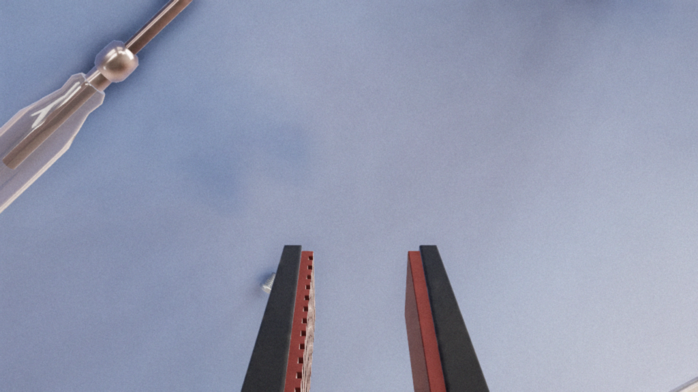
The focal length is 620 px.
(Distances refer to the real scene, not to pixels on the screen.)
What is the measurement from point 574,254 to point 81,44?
204mm

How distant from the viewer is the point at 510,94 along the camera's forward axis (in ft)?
0.687

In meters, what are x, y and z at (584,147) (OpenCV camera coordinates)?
(0.089, -0.019, 0.235)

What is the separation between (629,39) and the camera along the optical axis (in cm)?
22.0

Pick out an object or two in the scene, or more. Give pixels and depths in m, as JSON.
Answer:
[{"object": "small screwdriver", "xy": [46, 135], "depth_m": 0.143}]

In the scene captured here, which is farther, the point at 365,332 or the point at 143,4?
the point at 365,332

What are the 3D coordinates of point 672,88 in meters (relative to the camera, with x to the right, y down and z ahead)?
(0.126, -0.042, 0.240)

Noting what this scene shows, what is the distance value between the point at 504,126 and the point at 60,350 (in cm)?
15.9

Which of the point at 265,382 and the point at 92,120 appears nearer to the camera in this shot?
the point at 265,382

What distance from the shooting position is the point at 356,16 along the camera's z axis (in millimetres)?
175

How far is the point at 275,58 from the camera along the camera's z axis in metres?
0.171

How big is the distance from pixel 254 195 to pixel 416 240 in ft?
0.213

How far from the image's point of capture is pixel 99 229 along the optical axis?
17.2cm

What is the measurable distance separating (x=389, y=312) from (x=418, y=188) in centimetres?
5.1

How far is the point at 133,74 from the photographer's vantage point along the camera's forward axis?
0.158 m

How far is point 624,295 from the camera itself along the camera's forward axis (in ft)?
0.945

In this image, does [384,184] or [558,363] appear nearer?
[384,184]

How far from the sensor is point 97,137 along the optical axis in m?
0.161
